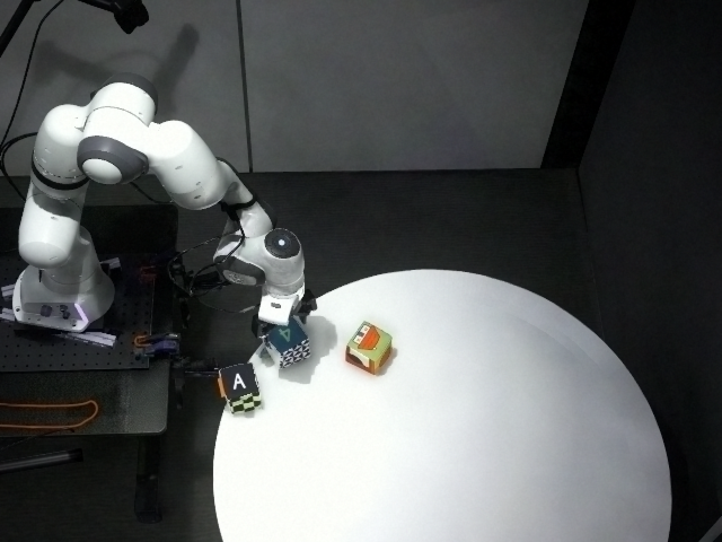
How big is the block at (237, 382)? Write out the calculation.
Actual size ≈ 10.6 cm
Opposite edges: (233, 365), (245, 411)
Size in pixels = √((245 - 233)² + (411 - 365)²) = 48 px
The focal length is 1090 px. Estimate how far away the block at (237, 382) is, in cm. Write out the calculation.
Distance = focal length × actual size / size in pixels = 1090 × 10.6 / 48 = 240.7 cm
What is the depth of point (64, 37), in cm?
309.9
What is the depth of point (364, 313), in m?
2.571
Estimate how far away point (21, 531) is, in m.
3.017
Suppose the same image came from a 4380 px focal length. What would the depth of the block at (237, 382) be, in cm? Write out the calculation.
Distance = focal length × actual size / size in pixels = 4380 × 10.6 / 48 = 967.2 cm
